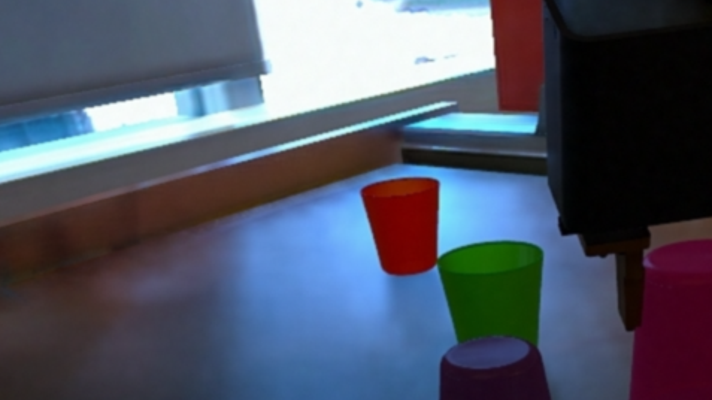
[INFO] the red-orange plastic cup at pixel (414, 206) - width: 7 cm.
[INFO] true distance the green plastic cup at pixel (481, 306) to the red-orange plastic cup at pixel (414, 206): 27 cm.
[INFO] which nearer the green plastic cup at pixel (481, 306) vs the red-orange plastic cup at pixel (414, 206): The green plastic cup.
